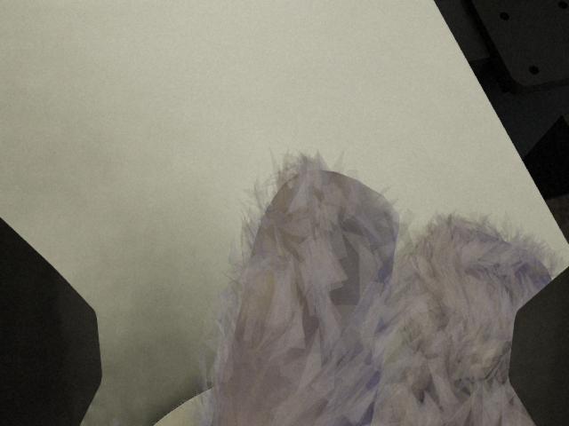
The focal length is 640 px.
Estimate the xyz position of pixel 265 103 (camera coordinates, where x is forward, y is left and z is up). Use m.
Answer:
(0.319, 0.009, 0.055)

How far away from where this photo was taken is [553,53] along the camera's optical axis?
37.3 centimetres

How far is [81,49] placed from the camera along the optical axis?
0.32 metres

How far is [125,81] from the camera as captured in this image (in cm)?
31.7

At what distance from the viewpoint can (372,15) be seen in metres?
0.35

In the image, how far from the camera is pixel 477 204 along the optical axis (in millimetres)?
307

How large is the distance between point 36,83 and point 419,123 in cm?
18.9

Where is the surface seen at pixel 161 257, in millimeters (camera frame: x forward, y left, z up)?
(281, 54, -20)

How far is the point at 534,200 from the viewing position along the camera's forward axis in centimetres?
31.0

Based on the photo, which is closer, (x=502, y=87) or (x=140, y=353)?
(x=140, y=353)

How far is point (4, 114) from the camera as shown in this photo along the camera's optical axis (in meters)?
0.30

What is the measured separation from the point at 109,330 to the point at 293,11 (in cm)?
19.2

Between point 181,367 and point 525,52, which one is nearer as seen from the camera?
point 181,367

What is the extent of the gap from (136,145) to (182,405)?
0.401ft

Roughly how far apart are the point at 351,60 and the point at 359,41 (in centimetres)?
1.4

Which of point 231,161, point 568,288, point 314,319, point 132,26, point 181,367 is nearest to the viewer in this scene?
point 568,288

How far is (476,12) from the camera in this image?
0.38 meters
